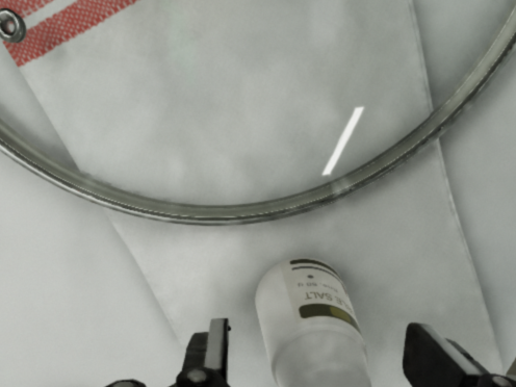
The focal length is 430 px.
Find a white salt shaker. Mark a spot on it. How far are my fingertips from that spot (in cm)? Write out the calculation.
Where the fingertips would meet: at (312, 338), depth ≈ 16.6 cm
White salt shaker: at (320, 305), depth ≈ 16.1 cm
Ahead = object depth − fingertip depth = 16.1 − 16.6 = -0.5 cm
Right of the fingertips ≈ 0.2 cm
Down from the fingertips ≈ -1.3 cm
Straight-line distance = √(ahead² + right² + down²) = √((-0.5)² + 0.2² + (-1.3)²) = 1.4 cm
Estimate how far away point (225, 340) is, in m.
0.134
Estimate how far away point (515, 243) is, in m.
0.202
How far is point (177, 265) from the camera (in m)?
0.198
